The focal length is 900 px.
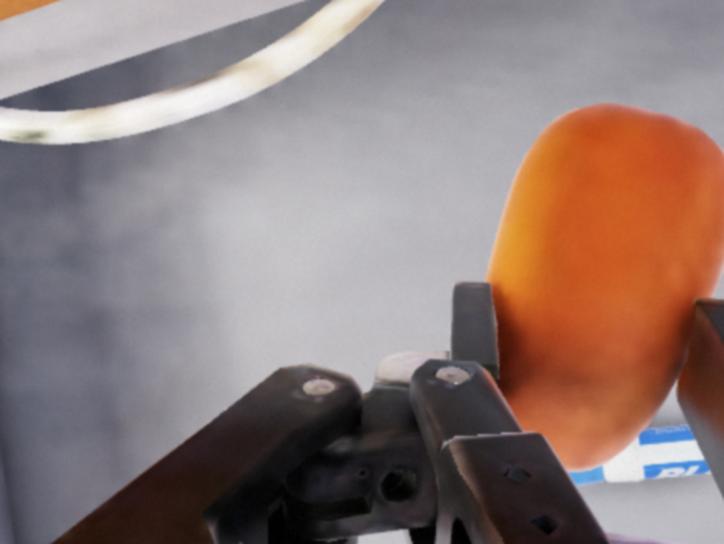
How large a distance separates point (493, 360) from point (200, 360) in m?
0.23

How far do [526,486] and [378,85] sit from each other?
10.64 inches

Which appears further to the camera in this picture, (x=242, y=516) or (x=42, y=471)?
(x=42, y=471)

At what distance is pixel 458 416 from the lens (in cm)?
11.4

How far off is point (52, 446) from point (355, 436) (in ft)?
0.91

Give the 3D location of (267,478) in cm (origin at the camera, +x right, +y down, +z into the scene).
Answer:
(-1.1, 2.4, 10.5)

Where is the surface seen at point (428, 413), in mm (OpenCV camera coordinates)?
(9, 18, 116)

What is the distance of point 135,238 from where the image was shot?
0.36 metres

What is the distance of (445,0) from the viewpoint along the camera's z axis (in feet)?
1.13

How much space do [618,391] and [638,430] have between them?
1.3 cm

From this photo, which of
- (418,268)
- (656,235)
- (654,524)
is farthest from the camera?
(418,268)

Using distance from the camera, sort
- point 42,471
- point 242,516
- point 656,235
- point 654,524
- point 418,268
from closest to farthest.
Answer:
1. point 242,516
2. point 656,235
3. point 654,524
4. point 418,268
5. point 42,471

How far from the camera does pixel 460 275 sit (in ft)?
1.08

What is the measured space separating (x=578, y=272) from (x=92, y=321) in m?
0.25

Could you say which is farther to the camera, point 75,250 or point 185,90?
point 75,250

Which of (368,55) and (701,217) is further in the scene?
(368,55)

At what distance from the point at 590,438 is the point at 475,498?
0.07 meters

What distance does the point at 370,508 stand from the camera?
12.4 cm

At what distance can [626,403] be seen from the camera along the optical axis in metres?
0.15

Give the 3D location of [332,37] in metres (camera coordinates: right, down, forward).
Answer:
(-0.006, -0.047, 0.181)

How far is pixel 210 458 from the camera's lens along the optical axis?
0.10 metres

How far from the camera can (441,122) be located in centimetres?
33.9

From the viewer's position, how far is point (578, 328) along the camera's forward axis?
0.15 m
